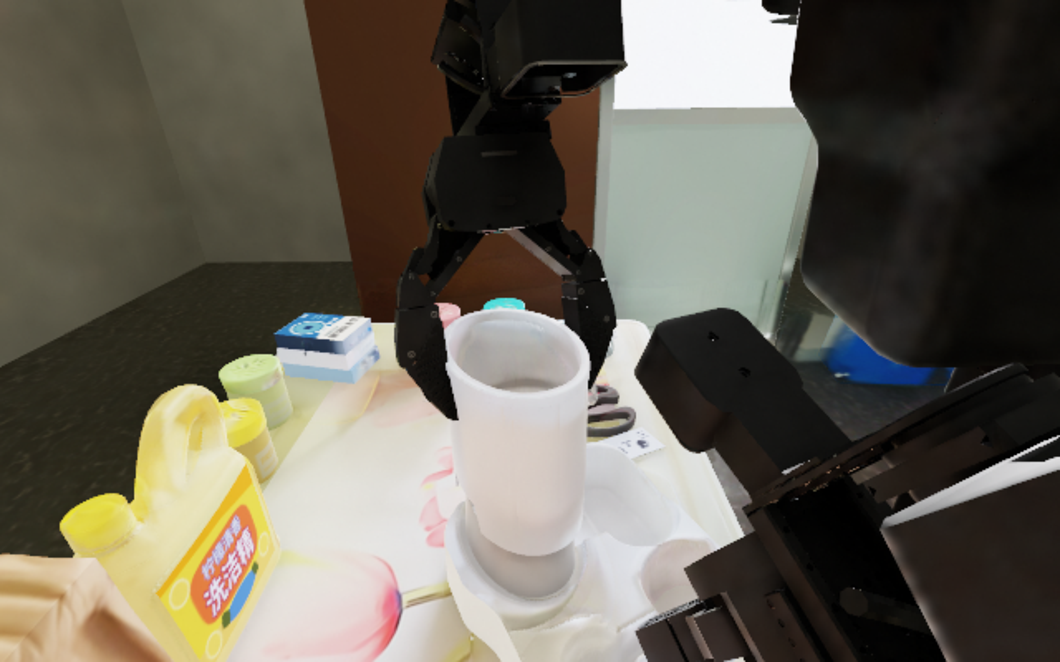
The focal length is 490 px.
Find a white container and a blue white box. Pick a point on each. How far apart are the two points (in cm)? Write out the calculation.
White container: pixel (519, 376), depth ≈ 39.7 cm
Blue white box: pixel (337, 359), depth ≈ 67.1 cm
Difference across the image ≈ 25.8 cm
Depth difference = 67.1 - 39.7 = 27.4 cm
Straight-line distance = √(difference across the image² + depth difference²) = √(25.8² + 27.4²) = 37.6 cm
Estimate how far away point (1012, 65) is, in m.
0.218
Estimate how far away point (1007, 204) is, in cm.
27.1
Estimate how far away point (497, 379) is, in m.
0.401
